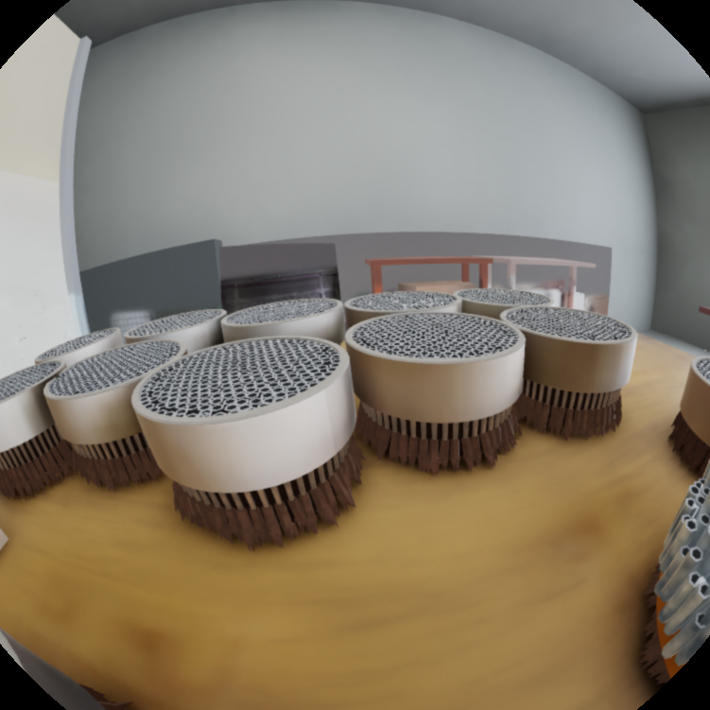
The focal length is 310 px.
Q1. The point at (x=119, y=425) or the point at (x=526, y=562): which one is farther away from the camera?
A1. point at (x=119, y=425)

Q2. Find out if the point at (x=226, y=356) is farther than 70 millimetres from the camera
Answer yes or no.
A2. yes

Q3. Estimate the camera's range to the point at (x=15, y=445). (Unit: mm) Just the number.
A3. 91

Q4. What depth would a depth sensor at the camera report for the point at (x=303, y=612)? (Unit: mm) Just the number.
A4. 72

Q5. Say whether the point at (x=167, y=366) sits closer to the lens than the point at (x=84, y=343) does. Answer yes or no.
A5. yes

